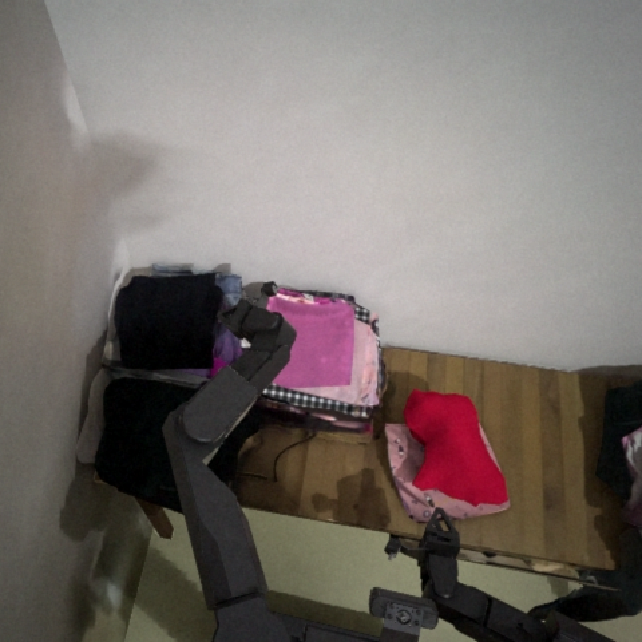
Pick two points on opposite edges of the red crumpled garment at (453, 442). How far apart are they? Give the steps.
Real size ≈ 24.1 cm
Endpoints: (447, 393), (461, 499)
Apparent size = √((461 − 447)² + (499 − 393)²) = 107 px
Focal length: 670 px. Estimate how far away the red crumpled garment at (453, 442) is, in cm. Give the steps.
Depth = focal length × real size / apparent size = 670 × 24.1 / 107 = 150.9 cm
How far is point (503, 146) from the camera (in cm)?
117.9
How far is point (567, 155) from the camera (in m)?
1.168
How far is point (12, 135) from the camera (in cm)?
107.0
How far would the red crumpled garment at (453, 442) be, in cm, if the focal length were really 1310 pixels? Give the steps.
Depth = focal length × real size / apparent size = 1310 × 24.1 / 107 = 295.1 cm
